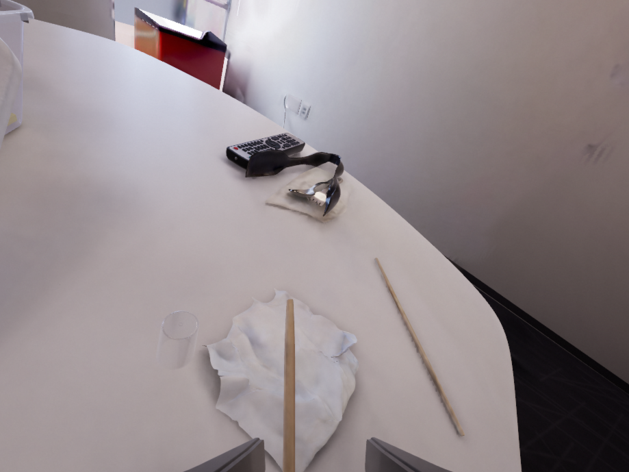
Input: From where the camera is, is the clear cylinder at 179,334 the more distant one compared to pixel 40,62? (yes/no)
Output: No
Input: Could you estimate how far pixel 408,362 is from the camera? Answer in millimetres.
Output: About 267 millimeters
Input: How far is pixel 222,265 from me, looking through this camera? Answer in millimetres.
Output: About 272 millimeters
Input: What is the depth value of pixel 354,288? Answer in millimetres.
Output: About 323 millimeters
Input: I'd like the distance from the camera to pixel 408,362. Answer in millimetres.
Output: About 267 millimeters
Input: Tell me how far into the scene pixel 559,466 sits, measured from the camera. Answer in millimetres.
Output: About 1129 millimeters
